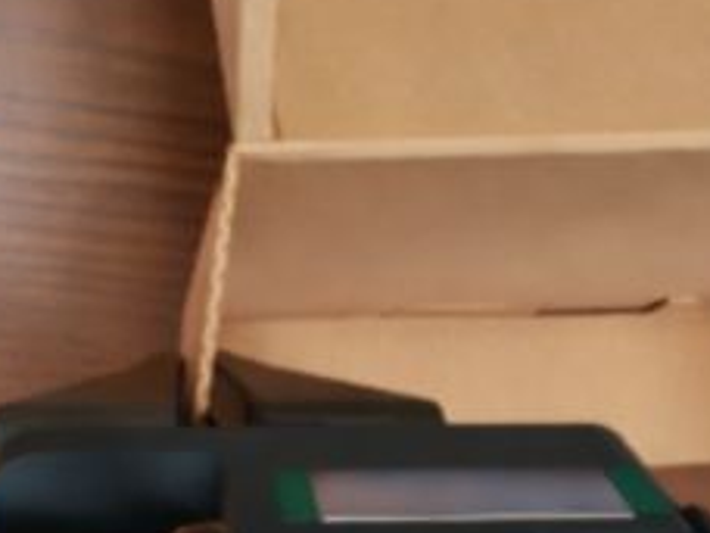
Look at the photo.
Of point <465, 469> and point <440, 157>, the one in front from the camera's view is point <465, 469>.
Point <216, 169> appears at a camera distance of 24.7 cm.
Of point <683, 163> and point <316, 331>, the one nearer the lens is point <683, 163>.
